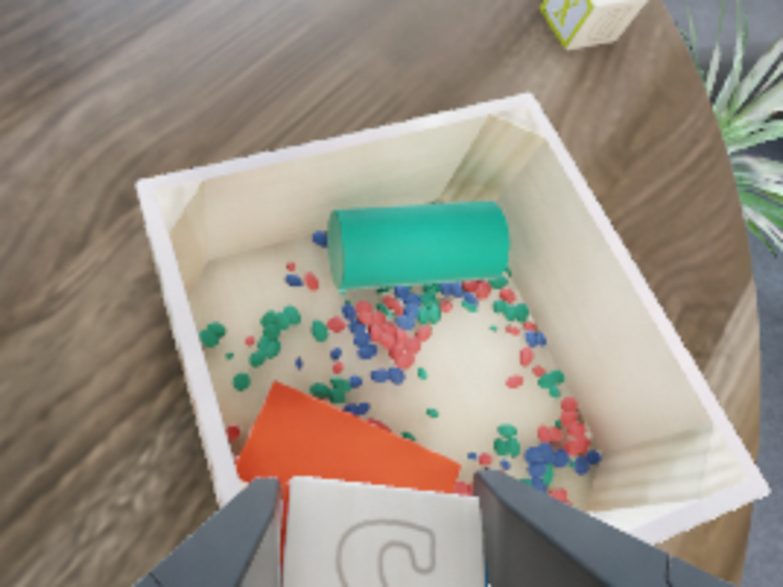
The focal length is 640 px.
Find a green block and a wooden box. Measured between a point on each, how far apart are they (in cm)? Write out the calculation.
Green block: at (375, 243), depth ≈ 21.4 cm
Wooden box: at (623, 389), depth ≈ 20.0 cm
Gap across the image ≈ 8.9 cm
Depth gap = 21.4 − 20.0 = 1.4 cm
Distance = √(gap across the image² + depth gap²) = √(8.9² + 1.4²) = 9.0 cm
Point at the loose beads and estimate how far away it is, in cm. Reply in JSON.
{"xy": [433, 313], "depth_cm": 23.1}
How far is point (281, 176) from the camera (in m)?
0.20
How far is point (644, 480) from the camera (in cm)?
18.7
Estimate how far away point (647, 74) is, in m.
0.31
